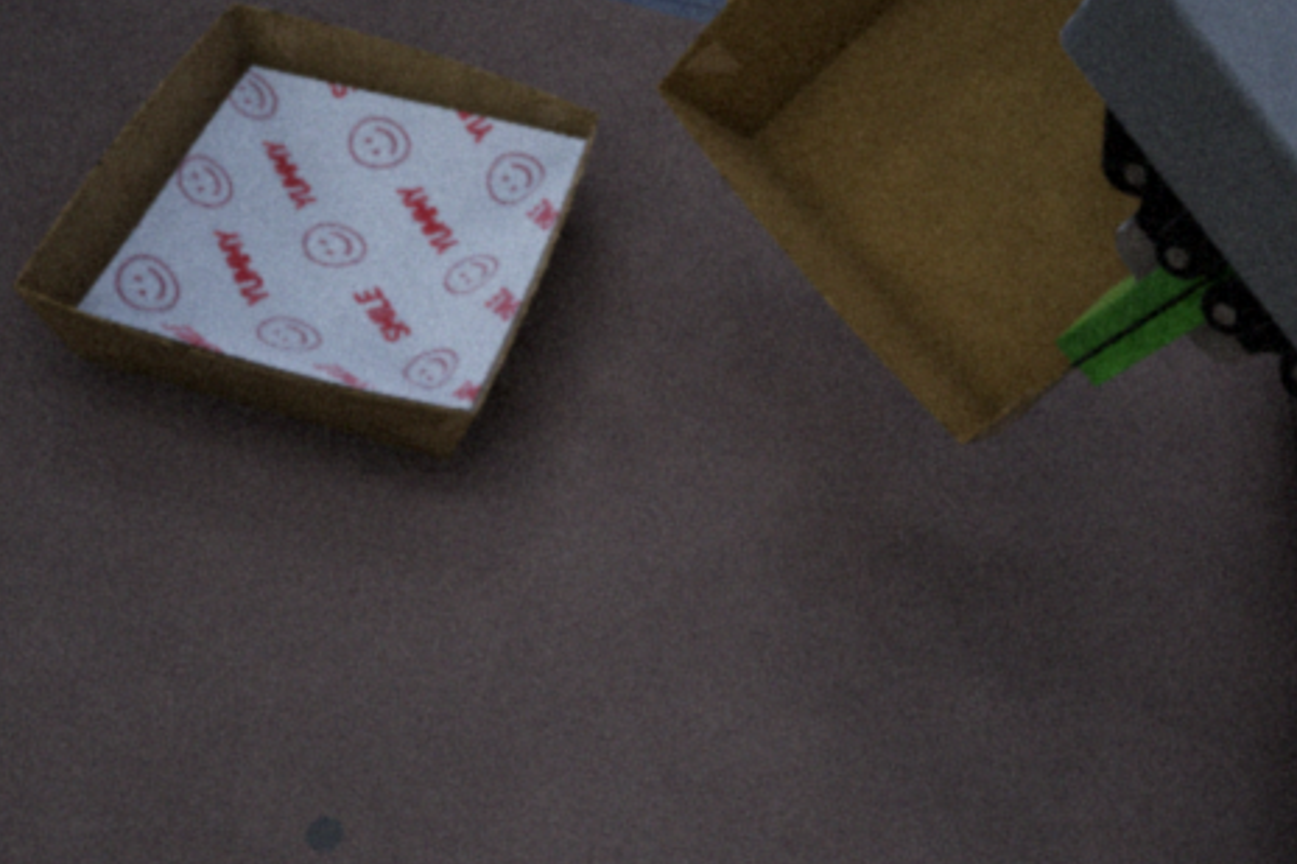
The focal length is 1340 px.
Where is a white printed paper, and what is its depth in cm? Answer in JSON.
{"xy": [353, 261], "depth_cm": 43.2}
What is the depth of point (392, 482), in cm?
38.9
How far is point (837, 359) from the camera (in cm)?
46.3
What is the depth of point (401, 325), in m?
0.418
